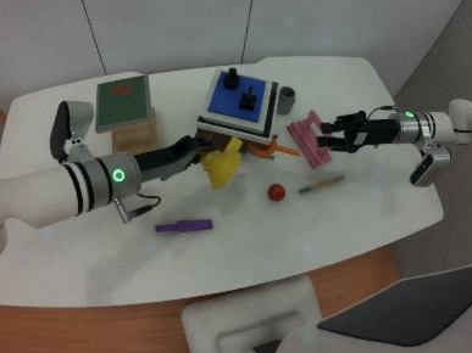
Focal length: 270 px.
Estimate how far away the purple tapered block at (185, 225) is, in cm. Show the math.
True span ≈ 11.4 cm
Edges: (155, 227), (211, 224)
Span in pixels = √((211 − 155)² + (227 − 224)²) = 56 px
Distance from the camera = focal length × true span / span in pixels = 270 × 11.4 / 56 = 55.0 cm
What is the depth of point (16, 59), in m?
0.560
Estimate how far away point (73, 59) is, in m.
0.634
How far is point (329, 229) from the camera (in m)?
0.547
